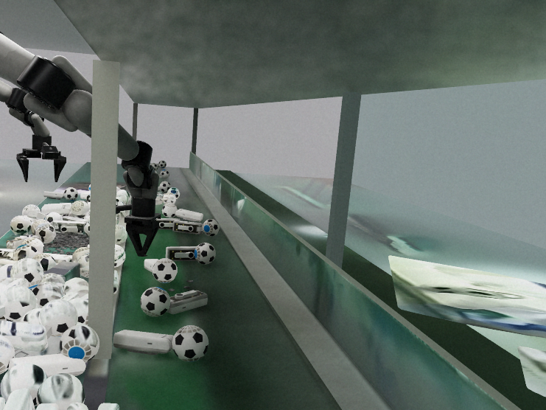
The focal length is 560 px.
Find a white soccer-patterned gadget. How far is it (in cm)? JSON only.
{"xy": [187, 345], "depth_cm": 95.0}
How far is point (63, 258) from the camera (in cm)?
148.0
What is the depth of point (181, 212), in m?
2.31
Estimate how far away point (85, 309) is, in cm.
106.1
